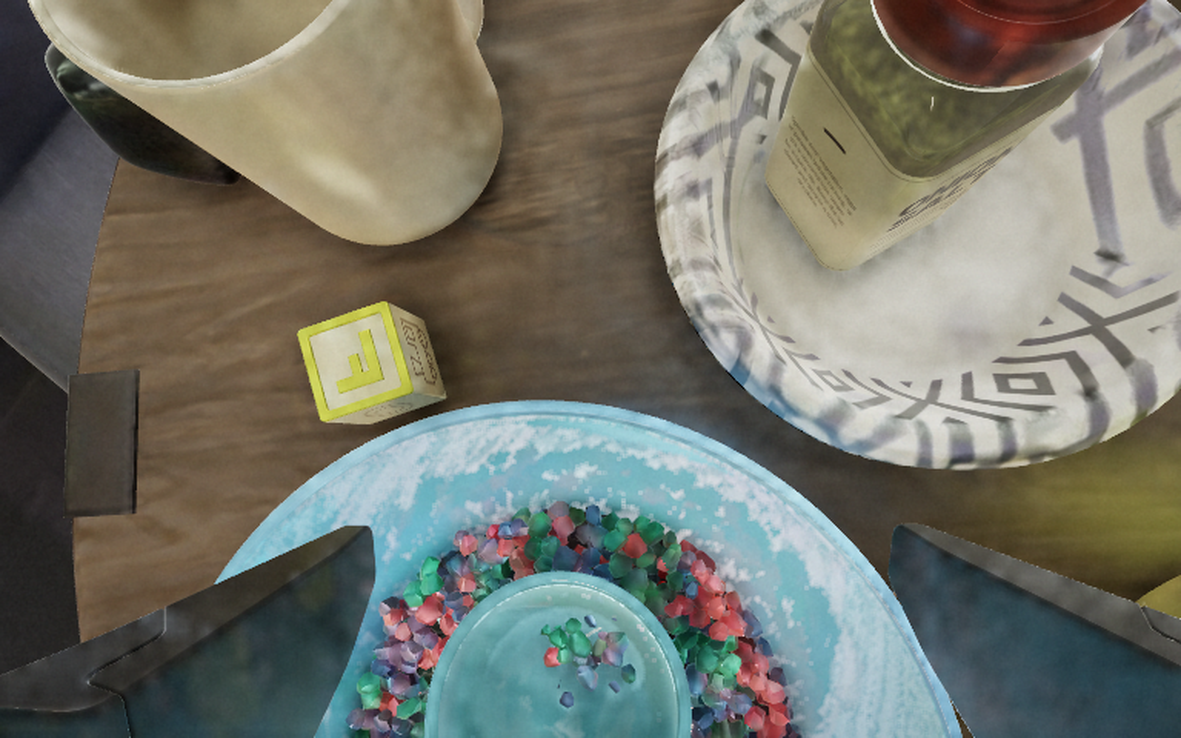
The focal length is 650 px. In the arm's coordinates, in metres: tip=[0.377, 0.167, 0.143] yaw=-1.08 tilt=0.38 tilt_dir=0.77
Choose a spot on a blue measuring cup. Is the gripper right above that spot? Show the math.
Blue measuring cup: at (485, 660)
Spot straight below the gripper: (642, 511)
Gap right in the image ≈ -0.043 m
Gap up in the image ≈ -0.040 m
Image right, in the arm's axes = (cos(yaw), sin(yaw)) = (cos(-1.08), sin(-1.08)) = (0.471, -0.882)
Image up, in the arm's axes = (-sin(yaw), cos(yaw)) = (0.882, 0.471)
Move = gap right · image right + gap up · image up = -0.043 · (0.471, -0.882) + (-0.040) · (0.882, 0.471) = (-0.056, 0.019) m
Target = tip + move = (0.377, 0.167) + (-0.056, 0.019) = (0.321, 0.186) m
Length of the move = √((-0.056)² + 0.019²) = 0.059 m
Lined up (within 0.02 m)? 0.059 ≥ 0.02, so no
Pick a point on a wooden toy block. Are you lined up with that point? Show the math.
Wooden toy block: at (392, 346)
Spot straight below the gripper: (642, 511)
Gap right in the image ≈ -0.071 m
Gap up in the image ≈ 0.047 m
Image right, in the arm's axes = (cos(yaw), sin(yaw)) = (cos(-1.08), sin(-1.08)) = (0.471, -0.882)
Image up, in the arm's axes = (-sin(yaw), cos(yaw)) = (0.882, 0.471)
Move = gap right · image right + gap up · image up = -0.071 · (0.471, -0.882) + 0.047 · (0.882, 0.471) = (0.008, 0.085) m
Target = tip + move = (0.377, 0.167) + (0.008, 0.085) = (0.385, 0.252) m
Length of the move = √(0.008² + 0.085²) = 0.085 m
Lined up (within 0.02 m)? 0.085 ≥ 0.02, so no
